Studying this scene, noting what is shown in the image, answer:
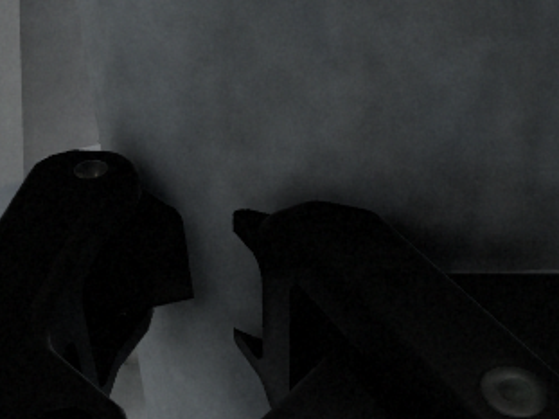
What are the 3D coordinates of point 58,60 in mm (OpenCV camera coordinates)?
(-157, -107, 610)

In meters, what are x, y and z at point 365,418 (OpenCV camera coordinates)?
(0.008, 0.020, 0.081)

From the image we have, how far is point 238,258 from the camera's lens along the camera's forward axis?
0.112 m

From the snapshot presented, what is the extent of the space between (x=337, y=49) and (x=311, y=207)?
0.020m

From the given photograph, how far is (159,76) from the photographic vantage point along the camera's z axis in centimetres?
10.4

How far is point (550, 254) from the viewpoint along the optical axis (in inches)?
3.89

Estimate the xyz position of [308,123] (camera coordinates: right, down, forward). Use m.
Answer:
(0.003, -0.010, 0.094)

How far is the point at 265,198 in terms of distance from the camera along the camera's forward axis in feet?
0.339

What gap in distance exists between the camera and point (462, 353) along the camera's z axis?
0.257 feet

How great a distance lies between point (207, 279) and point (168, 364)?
29mm

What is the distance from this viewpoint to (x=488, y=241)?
0.097 m

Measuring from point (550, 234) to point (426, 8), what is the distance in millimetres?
33

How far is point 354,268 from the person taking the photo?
0.089m

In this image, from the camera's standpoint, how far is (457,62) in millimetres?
84

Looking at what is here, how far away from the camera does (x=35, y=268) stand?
0.319 feet
